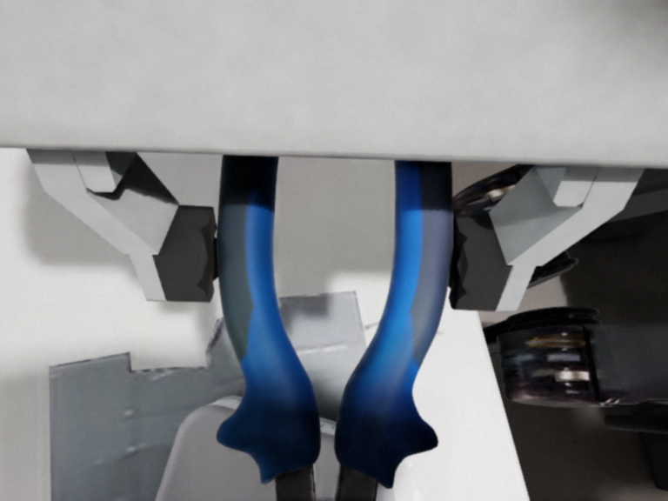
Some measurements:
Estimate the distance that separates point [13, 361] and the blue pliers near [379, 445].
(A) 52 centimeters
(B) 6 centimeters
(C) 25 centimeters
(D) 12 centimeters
C
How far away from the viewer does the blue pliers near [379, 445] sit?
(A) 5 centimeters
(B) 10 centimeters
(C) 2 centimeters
B
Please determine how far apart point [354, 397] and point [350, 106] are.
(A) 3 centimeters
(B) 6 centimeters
B
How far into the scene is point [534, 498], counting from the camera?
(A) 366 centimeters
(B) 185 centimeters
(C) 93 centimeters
C
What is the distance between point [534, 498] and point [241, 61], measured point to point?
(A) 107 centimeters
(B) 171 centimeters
A
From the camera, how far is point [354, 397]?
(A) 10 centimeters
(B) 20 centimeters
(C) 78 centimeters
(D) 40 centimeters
A
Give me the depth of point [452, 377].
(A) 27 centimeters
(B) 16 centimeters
A
